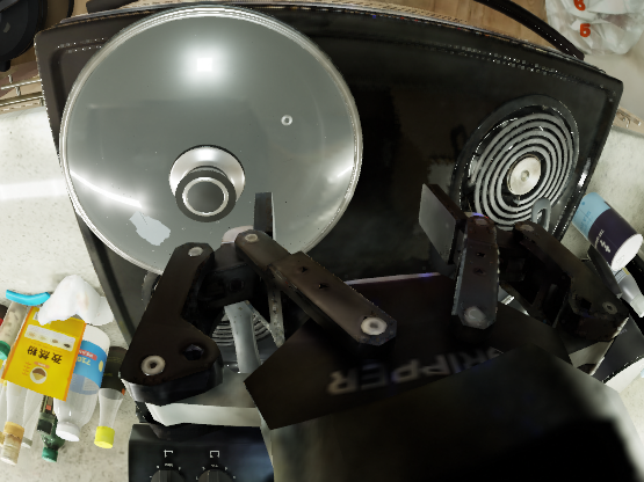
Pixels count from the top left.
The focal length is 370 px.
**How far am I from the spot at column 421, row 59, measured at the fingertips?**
About 25.3 cm from the spot at column 421, row 59.

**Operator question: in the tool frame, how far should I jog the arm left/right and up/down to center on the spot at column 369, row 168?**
You'd move 7.5 cm right and 6.7 cm down.

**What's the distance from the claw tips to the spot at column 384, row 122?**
Around 23.9 cm, I'd say.

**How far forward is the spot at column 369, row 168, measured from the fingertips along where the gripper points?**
About 23.0 cm along the axis.

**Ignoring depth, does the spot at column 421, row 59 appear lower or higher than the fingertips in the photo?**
The spot at column 421, row 59 is higher in the photo.

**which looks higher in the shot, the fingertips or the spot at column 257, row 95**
The spot at column 257, row 95 is higher in the shot.

